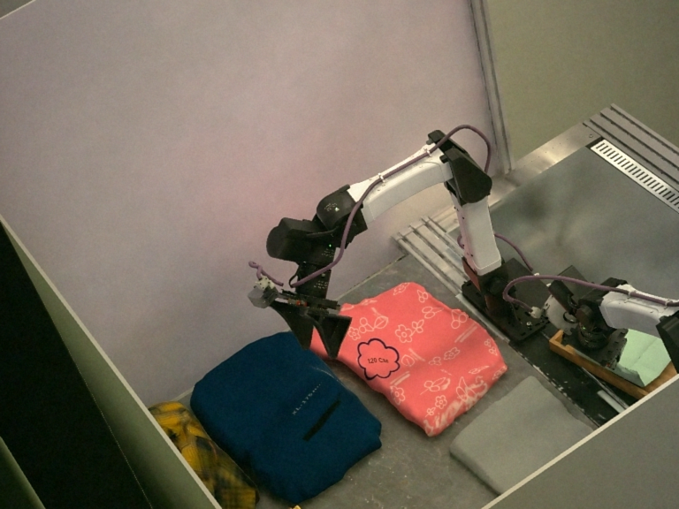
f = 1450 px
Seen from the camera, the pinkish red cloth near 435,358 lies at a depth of 2.8 metres.
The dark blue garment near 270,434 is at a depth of 2.7 metres.
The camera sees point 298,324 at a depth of 2.6 metres.
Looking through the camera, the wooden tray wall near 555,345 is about 2.8 metres away.
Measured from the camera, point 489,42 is 2.9 metres away.
